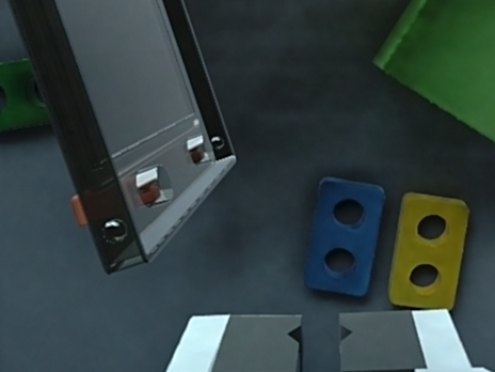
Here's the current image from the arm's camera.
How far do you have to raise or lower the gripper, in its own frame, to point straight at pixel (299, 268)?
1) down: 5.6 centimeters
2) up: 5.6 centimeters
1
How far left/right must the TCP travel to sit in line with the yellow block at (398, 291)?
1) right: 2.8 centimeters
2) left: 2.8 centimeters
1
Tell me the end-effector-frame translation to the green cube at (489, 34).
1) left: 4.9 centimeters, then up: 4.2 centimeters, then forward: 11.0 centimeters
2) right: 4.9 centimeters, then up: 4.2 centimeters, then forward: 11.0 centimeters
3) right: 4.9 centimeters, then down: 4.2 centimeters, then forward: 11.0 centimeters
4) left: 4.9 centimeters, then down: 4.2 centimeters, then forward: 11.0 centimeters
2
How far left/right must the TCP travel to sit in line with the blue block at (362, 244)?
Right: 1.4 centimeters
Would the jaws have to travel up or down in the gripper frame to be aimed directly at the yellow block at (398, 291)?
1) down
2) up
1
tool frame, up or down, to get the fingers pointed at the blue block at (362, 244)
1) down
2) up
1
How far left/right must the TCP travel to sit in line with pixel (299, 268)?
Left: 1.2 centimeters
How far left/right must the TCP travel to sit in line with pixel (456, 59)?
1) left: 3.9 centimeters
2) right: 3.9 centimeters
2
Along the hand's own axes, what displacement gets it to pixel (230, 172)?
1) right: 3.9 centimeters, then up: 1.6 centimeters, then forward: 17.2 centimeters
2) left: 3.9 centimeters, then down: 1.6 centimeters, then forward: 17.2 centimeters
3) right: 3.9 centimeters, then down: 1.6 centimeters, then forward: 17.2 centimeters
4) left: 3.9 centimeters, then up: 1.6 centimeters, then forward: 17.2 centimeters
2
